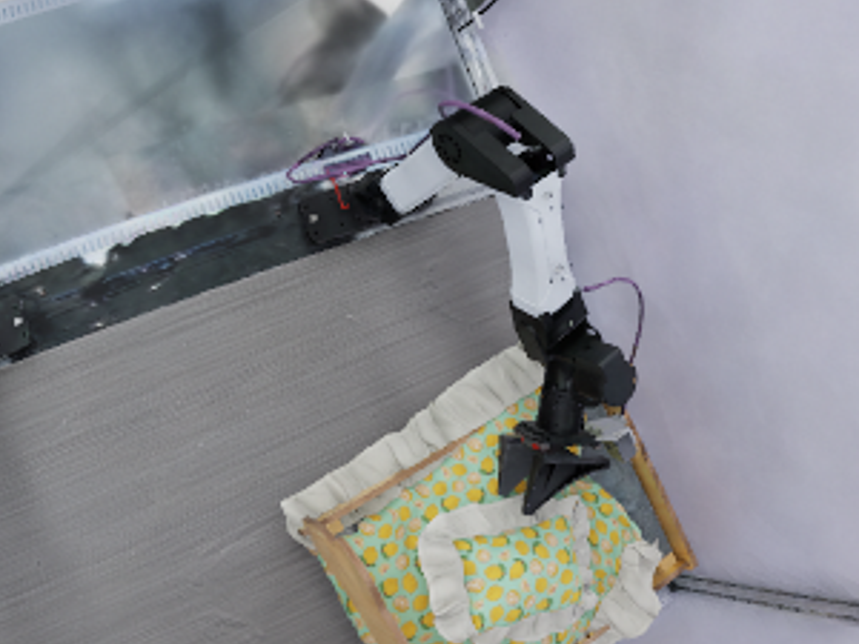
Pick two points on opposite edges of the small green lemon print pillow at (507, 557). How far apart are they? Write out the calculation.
Physical span ≈ 19.1 cm
Endpoints: (495, 501), (525, 640)
Apparent span = √((525 - 495)² + (640 - 501)²) = 142 px
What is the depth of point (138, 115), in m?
1.12
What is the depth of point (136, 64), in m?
1.13
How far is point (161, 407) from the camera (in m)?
1.09
